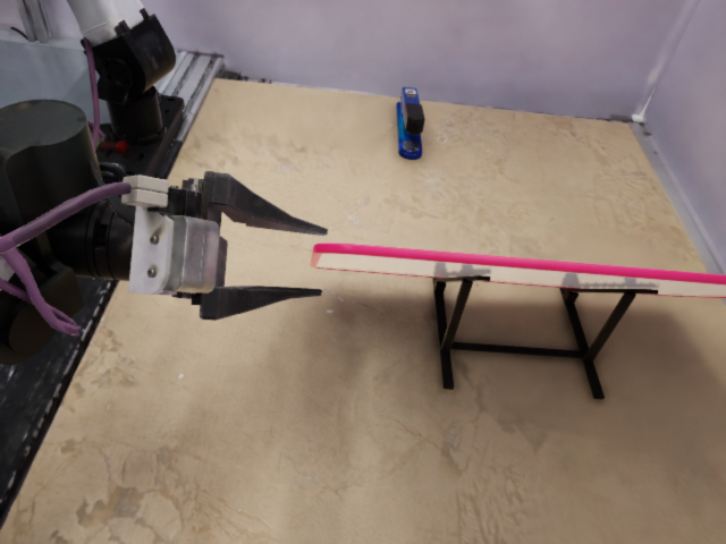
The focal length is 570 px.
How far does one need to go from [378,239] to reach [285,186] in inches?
6.06

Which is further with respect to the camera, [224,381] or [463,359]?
[463,359]

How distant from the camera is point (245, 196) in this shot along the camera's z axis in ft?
1.310

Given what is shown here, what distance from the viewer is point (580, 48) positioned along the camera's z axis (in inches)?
37.00

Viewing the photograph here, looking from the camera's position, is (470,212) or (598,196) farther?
(598,196)

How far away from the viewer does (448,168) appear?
32.50 inches

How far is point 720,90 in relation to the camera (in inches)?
31.74

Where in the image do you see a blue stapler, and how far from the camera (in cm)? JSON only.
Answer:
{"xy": [411, 137], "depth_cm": 85.4}

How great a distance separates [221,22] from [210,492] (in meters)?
0.769

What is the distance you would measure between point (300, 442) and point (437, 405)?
5.34 inches

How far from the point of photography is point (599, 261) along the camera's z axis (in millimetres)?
715

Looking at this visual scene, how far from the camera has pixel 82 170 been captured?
0.356 meters

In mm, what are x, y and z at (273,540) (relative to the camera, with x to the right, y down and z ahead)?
(-70, 211, 448)

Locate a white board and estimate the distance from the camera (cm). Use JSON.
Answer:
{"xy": [515, 265], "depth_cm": 33.2}

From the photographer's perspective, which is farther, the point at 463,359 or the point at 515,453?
the point at 463,359

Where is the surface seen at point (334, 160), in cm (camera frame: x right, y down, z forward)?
(-4.1, -15.9, 81.2)

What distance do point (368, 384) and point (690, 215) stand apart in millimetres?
575

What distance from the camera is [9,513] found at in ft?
1.452

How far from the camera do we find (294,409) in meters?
0.529

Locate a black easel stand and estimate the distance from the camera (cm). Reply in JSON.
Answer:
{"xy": [446, 340], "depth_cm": 57.3}
